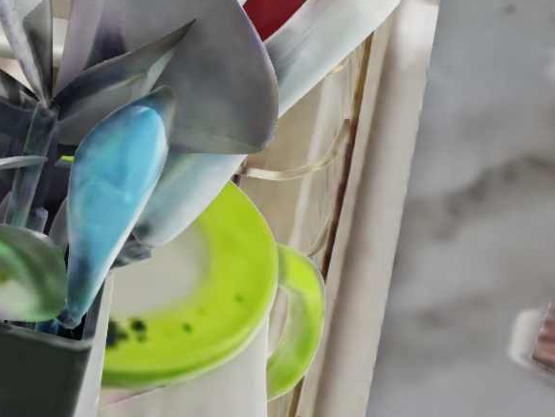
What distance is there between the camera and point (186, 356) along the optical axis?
0.731 m

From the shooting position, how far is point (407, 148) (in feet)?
3.289

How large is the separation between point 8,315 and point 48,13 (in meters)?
0.062

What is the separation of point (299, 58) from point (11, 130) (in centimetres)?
5.5

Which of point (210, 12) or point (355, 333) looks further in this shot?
point (355, 333)

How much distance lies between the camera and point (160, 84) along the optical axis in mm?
605

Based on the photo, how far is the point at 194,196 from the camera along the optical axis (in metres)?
0.618

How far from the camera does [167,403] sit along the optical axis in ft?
2.429

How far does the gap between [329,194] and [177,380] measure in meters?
0.275

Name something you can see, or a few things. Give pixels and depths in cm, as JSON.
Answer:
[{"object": "whitish utensil", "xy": [296, 41], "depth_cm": 59.2}, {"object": "translucent green spoon", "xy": [34, 277], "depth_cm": 59.4}]

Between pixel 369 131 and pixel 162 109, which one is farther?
pixel 369 131

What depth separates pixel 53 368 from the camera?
24.30 inches

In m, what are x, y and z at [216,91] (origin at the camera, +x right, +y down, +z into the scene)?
(-0.011, -0.021, 0.595)

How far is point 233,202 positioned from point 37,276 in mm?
182

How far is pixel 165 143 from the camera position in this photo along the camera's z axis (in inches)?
23.19

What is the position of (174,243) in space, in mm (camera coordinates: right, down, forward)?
(-24, 8, 759)

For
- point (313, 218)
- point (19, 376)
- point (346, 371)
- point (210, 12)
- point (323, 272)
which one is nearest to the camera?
point (210, 12)

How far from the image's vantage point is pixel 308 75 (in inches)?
23.52
